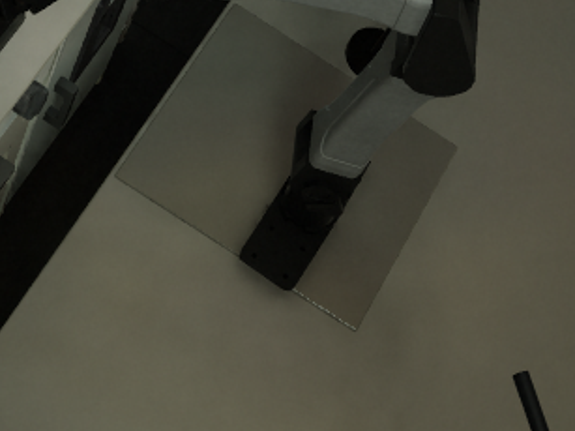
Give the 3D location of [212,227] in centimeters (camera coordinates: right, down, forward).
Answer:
(-8.1, 1.3, 165.0)

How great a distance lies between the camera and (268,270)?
64.31 inches

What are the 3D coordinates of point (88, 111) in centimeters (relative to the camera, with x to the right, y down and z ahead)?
(-28.3, -14.8, 216.2)

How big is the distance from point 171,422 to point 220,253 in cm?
20.1

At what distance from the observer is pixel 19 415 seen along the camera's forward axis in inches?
59.16

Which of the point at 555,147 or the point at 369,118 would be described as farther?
the point at 555,147

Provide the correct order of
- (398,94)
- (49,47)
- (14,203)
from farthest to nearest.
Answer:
1. (14,203)
2. (49,47)
3. (398,94)

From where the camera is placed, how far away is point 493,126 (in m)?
1.831

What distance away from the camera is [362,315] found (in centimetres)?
166.3

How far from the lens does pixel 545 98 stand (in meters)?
1.873

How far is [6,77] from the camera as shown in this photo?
1.512 metres

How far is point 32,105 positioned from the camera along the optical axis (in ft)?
5.184

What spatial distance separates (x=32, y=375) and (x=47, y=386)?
19mm

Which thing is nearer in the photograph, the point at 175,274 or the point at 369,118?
the point at 369,118

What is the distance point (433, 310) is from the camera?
1702 mm

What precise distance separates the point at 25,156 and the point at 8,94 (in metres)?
0.393

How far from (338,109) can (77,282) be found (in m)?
0.331

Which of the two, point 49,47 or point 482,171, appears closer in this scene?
point 49,47

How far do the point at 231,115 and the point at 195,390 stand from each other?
329 mm

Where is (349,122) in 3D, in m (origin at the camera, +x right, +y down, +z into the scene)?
(0.059, -0.089, 1.472)

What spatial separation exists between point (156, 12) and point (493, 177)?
0.688m

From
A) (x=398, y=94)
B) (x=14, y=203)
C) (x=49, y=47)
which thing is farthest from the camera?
(x=14, y=203)

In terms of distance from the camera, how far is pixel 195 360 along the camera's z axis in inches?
62.46
